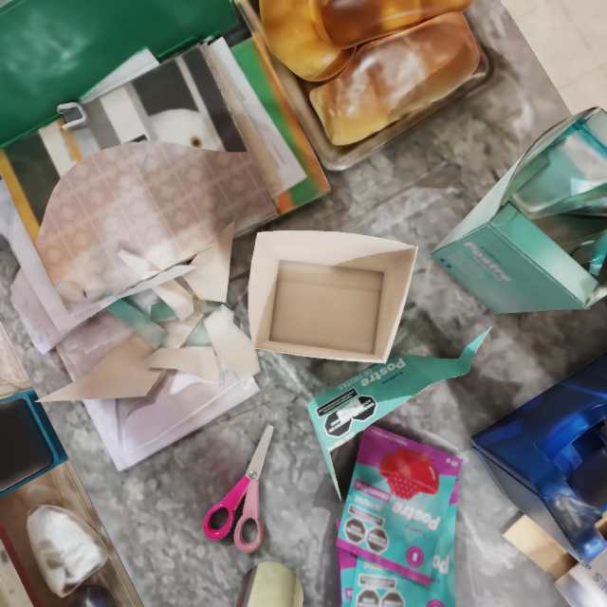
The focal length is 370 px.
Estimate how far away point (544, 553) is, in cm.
34.3
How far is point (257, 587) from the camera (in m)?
0.325
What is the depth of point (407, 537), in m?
0.329
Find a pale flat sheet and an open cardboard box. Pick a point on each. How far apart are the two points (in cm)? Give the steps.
Pale flat sheet: at (129, 445), depth ≈ 36.7 cm
Open cardboard box: at (366, 303), depth ≈ 36.0 cm
Gap in the image plane ≈ 27.1 cm
Depth gap = 36.7 - 36.0 = 0.7 cm
Total distance = √(gap in the image plane² + depth gap²) = √(27.1² + 0.7²) = 27.1 cm
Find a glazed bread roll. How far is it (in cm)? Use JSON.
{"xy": [370, 83], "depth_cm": 31.2}
